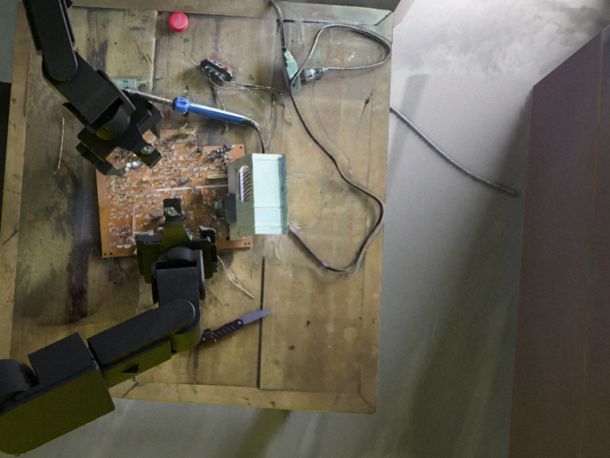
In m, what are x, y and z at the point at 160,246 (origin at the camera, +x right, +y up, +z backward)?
(-0.212, -0.026, -1.870)

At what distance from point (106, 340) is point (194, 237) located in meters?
0.35

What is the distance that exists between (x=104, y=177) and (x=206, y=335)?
0.30 meters

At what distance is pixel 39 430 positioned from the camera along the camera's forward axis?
168.4 centimetres

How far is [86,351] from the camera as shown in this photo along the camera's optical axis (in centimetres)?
171.2

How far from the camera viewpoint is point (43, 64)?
70.51 inches

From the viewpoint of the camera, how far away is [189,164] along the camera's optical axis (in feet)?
6.72

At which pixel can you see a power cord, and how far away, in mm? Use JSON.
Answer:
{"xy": [323, 265], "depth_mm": 2052}

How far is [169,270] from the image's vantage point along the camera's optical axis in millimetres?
1805

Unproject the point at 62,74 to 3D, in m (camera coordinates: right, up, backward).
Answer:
(-0.340, 0.216, -1.785)

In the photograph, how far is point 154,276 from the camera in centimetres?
181.9

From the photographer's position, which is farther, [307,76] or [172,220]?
[307,76]

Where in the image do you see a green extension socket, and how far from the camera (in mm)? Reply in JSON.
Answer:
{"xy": [290, 65], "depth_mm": 2055}

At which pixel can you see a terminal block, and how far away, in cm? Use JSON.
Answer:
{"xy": [223, 74], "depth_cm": 206.4}

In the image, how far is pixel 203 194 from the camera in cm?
204.7

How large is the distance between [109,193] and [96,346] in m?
0.38

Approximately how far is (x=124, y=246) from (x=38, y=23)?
41.0 centimetres

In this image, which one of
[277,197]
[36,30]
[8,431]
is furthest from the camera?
[277,197]

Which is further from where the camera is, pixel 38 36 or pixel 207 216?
pixel 207 216

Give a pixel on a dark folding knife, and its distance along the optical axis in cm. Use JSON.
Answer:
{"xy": [210, 335], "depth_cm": 202.3}

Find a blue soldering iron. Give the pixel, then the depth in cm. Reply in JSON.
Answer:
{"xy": [182, 108], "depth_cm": 203.7}

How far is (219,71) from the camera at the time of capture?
6.769ft
